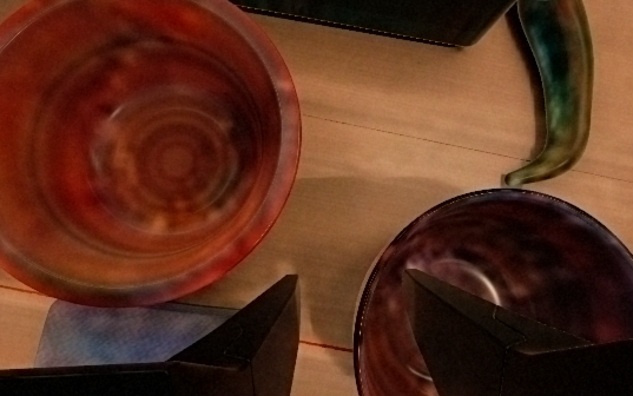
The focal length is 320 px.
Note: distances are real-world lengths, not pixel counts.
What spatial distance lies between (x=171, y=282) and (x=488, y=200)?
15.1 cm

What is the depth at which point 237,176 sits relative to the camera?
8.23 inches

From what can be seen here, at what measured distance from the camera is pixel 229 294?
207mm

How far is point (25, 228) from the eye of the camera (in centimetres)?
15.5

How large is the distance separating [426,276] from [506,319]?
31mm

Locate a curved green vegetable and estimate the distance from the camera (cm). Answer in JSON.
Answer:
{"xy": [556, 21], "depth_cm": 21.1}

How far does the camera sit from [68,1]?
0.165m

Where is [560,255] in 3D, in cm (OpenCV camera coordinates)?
(13.4, 3.2, 17.2)

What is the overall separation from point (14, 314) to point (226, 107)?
0.183 meters

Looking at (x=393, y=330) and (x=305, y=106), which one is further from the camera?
(x=305, y=106)

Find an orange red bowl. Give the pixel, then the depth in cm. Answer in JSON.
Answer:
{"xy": [51, 175], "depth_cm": 18.1}

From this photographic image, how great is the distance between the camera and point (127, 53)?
19.1 centimetres

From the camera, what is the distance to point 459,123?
0.752 feet

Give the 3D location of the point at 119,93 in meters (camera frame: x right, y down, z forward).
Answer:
(-0.123, -0.065, 0.208)

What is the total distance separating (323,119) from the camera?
0.227 metres

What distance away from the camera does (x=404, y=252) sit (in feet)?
0.643

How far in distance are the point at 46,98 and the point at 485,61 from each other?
0.278 metres

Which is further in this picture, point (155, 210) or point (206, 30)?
point (155, 210)

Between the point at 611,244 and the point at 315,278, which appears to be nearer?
the point at 611,244
